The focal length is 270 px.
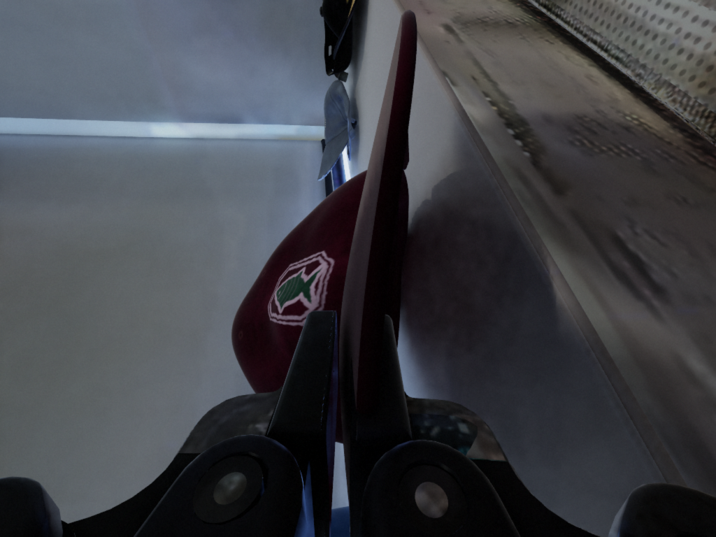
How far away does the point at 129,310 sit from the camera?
0.49 m

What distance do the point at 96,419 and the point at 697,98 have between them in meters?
0.72

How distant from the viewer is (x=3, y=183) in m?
0.67

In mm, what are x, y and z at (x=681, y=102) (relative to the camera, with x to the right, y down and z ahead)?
(229, -118, 193)

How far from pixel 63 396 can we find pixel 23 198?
0.55 m

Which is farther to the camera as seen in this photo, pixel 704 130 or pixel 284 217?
pixel 284 217

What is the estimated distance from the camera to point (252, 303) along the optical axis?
0.17 meters

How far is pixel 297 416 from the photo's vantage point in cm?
3.4

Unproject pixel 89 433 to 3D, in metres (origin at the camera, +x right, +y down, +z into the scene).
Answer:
(-0.379, 0.232, 0.384)

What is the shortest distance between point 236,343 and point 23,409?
19.51 inches

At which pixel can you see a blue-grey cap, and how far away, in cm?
(338,127), 57.5 cm

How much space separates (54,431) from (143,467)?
14.5cm

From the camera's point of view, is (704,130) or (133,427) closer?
(704,130)

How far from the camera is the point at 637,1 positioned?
0.703 feet

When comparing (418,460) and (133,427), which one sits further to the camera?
(133,427)

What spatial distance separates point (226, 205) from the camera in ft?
2.23

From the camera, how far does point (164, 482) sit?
0.03 m

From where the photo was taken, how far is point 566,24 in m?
0.28
